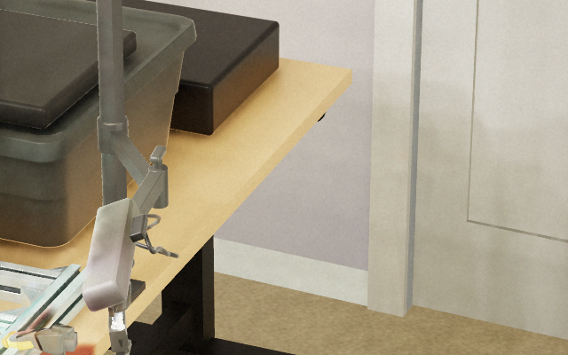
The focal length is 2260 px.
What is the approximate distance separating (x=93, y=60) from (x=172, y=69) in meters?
0.23

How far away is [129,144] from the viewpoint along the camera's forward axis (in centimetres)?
300.3

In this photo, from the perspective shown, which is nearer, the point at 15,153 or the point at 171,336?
the point at 15,153

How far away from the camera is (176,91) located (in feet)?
11.62

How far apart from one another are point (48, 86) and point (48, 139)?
0.357 ft

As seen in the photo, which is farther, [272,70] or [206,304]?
[206,304]

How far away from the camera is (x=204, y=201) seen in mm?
3431

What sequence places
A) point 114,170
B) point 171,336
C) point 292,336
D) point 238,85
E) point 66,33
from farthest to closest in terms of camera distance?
1. point 292,336
2. point 171,336
3. point 238,85
4. point 66,33
5. point 114,170

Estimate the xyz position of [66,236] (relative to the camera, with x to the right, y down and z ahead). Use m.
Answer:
(-0.316, 0.086, 3.273)

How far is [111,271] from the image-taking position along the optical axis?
2356mm

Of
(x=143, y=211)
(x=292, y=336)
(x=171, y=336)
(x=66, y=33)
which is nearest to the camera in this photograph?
(x=143, y=211)

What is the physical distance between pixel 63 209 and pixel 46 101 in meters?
0.17

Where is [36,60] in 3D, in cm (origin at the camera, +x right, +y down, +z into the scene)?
(-36.1, -17.1, 329.8)

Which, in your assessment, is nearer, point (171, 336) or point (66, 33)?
point (66, 33)

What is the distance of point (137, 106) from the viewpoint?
3396mm

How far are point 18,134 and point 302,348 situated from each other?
59.14 inches

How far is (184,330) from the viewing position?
4141 mm

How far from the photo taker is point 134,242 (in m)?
2.43

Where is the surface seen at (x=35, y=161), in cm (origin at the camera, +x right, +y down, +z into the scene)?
(-35.0, -2.2, 317.0)

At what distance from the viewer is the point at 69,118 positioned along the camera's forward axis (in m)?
3.22

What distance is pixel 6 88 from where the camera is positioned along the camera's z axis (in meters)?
3.21

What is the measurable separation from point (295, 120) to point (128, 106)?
41.8cm

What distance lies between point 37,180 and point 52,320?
0.796ft
